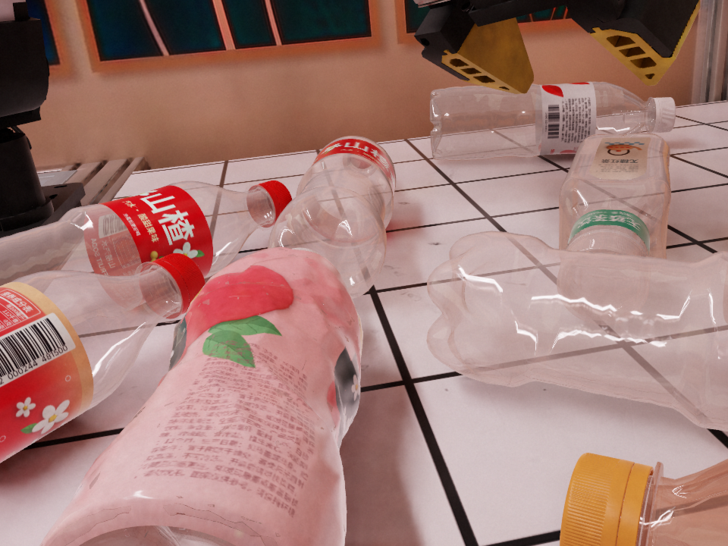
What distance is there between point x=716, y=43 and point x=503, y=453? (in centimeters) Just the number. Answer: 78.6
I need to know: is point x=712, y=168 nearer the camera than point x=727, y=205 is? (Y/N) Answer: N
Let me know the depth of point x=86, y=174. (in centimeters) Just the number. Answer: 75.1
